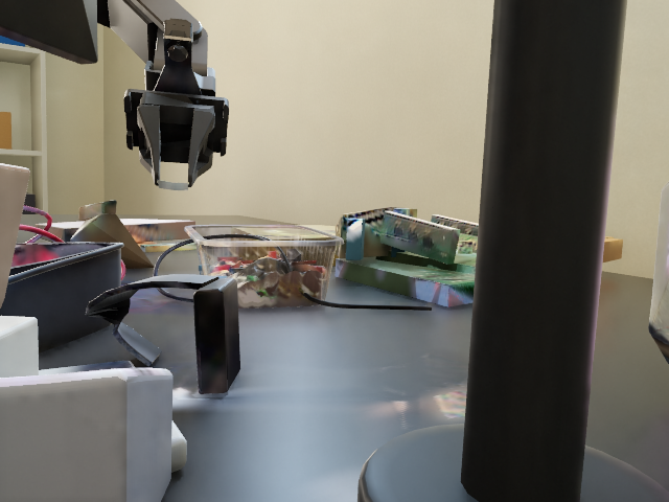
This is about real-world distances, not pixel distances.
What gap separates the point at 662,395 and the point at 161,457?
0.236 metres

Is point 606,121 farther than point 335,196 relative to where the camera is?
No

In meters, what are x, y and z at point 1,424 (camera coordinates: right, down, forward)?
(-0.065, 0.034, 0.111)

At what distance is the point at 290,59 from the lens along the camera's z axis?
1.367 meters

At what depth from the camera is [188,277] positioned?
265mm

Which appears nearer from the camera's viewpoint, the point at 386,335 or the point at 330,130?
the point at 386,335

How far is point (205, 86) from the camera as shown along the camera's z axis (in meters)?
0.604

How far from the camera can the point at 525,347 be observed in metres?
0.141

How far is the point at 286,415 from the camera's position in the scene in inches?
9.17

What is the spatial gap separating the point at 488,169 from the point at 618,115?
664 mm

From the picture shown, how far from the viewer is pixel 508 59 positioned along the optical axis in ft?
0.459

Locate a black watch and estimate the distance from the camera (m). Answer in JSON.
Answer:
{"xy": [209, 336], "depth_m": 0.248}

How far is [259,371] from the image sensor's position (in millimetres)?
286

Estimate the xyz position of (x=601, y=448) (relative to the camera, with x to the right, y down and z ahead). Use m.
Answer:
(0.101, 0.074, 0.215)

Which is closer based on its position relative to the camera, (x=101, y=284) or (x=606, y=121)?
(x=606, y=121)

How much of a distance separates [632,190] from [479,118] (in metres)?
0.275

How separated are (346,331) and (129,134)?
35.2 centimetres

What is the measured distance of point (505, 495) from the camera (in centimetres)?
14.6
